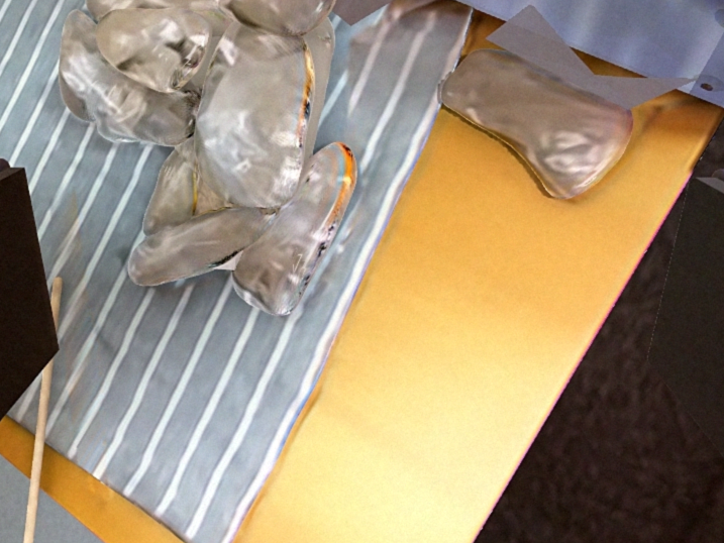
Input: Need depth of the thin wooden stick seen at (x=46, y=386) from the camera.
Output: 34.5 cm, roughly.
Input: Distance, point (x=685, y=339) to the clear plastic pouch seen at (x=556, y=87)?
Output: It comes to 23.8 cm.
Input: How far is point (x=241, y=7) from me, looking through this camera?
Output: Maybe 31.6 cm.
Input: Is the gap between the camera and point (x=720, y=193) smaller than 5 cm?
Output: no
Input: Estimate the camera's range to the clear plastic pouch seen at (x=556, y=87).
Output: Somewhere near 30.4 cm.
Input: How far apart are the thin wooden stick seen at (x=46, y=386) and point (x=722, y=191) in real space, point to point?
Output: My estimate is 34.5 cm.
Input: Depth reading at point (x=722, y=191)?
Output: It's about 8.2 cm away.
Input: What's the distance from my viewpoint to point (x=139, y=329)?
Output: It's 34.2 cm away.
